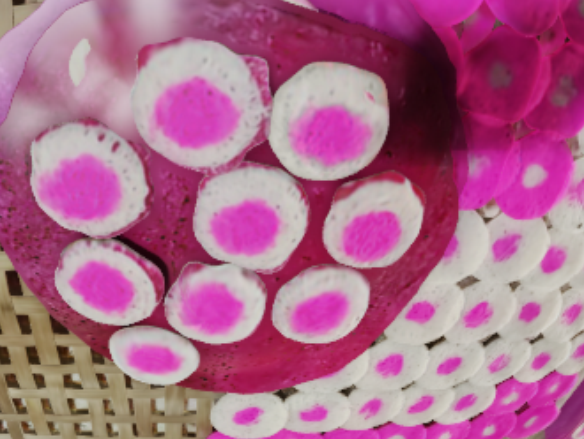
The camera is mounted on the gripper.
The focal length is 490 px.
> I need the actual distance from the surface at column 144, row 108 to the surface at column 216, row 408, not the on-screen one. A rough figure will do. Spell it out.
thirty-three centimetres
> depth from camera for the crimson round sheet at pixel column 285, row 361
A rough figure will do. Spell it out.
forty-four centimetres
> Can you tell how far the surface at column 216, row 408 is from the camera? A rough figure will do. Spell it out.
forty-eight centimetres
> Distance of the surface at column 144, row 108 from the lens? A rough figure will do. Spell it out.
twenty-eight centimetres
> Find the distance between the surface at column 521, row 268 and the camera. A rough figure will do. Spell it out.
forty-three centimetres
